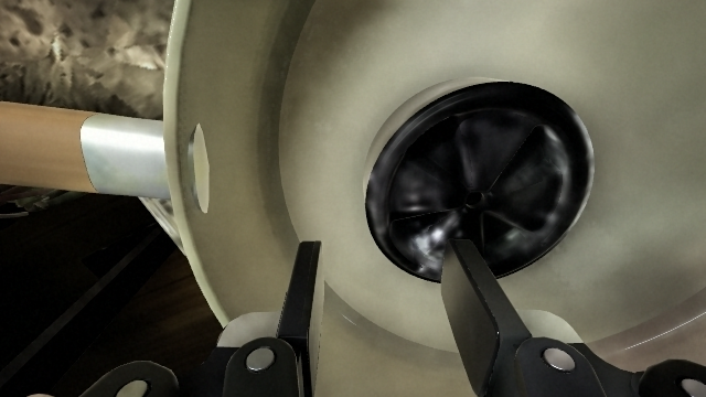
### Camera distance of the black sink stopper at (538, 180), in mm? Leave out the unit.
127

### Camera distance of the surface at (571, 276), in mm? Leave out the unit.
175

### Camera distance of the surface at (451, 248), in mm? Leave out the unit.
94

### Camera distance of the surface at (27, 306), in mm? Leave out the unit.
1350

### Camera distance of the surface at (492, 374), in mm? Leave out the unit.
69

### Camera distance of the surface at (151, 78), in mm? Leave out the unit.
138

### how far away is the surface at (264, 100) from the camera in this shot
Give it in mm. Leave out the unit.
132

